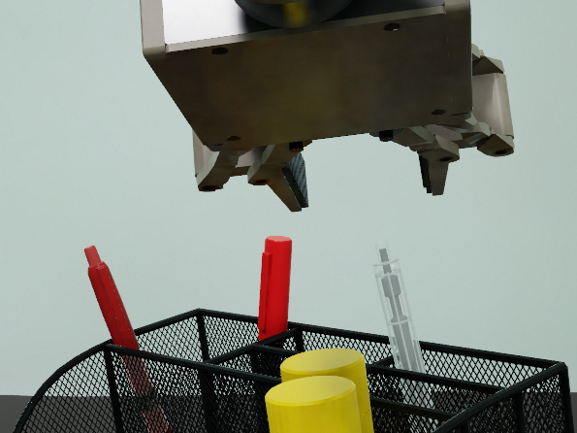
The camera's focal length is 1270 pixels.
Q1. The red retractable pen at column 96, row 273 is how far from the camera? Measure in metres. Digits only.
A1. 0.588

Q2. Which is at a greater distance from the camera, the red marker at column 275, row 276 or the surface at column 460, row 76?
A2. red marker at column 275, row 276

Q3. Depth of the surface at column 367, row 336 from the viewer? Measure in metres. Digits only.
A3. 0.549

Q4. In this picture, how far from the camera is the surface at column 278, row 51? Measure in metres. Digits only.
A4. 0.320

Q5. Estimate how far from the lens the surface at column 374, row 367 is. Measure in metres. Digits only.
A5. 0.509

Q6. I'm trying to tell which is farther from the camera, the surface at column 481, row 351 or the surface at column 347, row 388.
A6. surface at column 481, row 351

